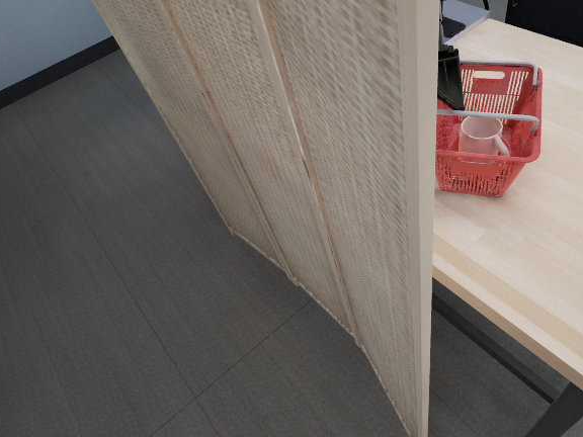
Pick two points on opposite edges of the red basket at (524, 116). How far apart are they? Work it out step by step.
Actual size ≈ 29.2 cm
Edges: (486, 196), (490, 60)
Size in the image = √((490 - 486)² + (196 - 60)²) = 136 px
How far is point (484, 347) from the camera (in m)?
1.261
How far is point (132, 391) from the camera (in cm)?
153.6
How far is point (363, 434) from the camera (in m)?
1.337
